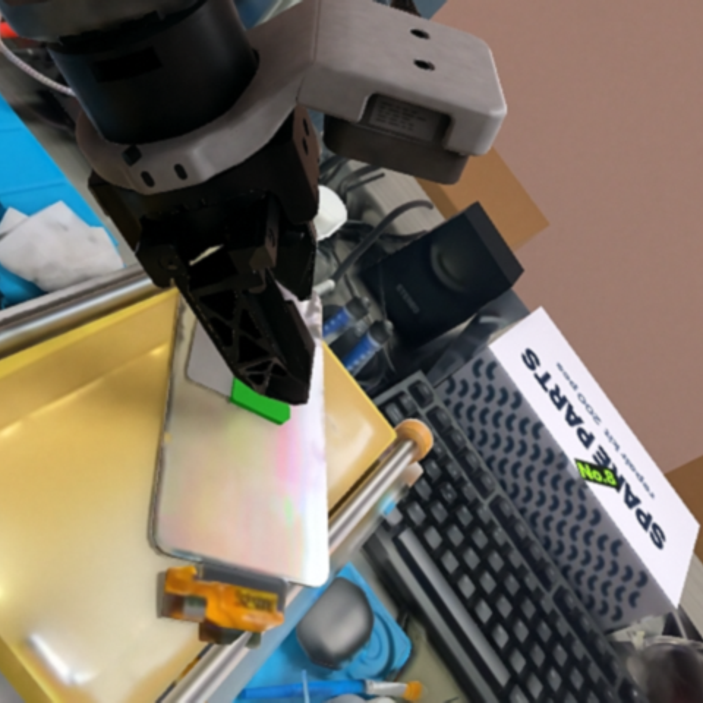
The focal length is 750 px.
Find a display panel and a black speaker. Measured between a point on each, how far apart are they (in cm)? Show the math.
Display panel: at (221, 511), depth: about 26.7 cm
Black speaker: at (441, 279), depth: about 62.6 cm
Difference in the image plane: about 15.2 cm
Depth difference = 62.6 - 26.7 = 35.9 cm
Total distance = sqrt(difference in the image plane^2 + depth difference^2) = sqrt(15.2^2 + 35.9^2) = 39.0 cm
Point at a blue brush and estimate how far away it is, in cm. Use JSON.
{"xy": [322, 690], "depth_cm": 38.9}
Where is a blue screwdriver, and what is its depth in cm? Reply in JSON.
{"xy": [366, 349], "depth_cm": 43.4}
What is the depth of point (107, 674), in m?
0.214
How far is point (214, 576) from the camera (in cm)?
25.0
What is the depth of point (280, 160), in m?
0.211
